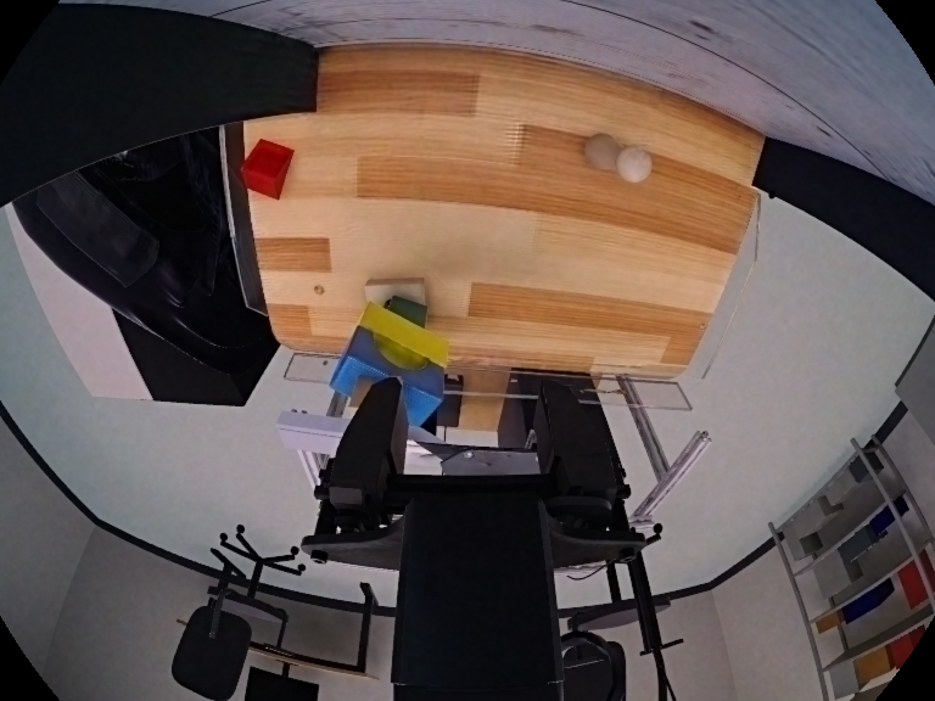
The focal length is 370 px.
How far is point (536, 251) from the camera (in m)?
0.257
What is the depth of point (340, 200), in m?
0.233
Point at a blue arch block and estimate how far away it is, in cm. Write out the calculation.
Pixel: (424, 380)
Edge pixels: (342, 355), (439, 403)
Apparent size = sqrt((439 - 342)^2 + (403 - 355)^2) = 108 px
Actual size ≈ 6.1 cm
Depth = focal length * actual size / apparent size = 370 * 6.1 / 108 = 20.9 cm
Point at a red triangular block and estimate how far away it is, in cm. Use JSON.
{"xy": [270, 167], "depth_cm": 20.2}
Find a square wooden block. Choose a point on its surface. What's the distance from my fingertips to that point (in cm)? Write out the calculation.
Where the fingertips would meet: pixel (471, 400), depth ≈ 14.3 cm
Square wooden block: pixel (379, 290), depth ≈ 26.4 cm
Ahead = object depth - fingertip depth = 26.4 - 14.3 = 12.1 cm
Right of the fingertips ≈ -6.6 cm
Down from the fingertips ≈ -6.4 cm
Total distance = sqrt(ahead^2 + right^2 + down^2) = sqrt(12.1^2 + (-6.6)^2 + (-6.4)^2) = 15.2 cm
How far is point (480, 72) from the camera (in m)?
0.183
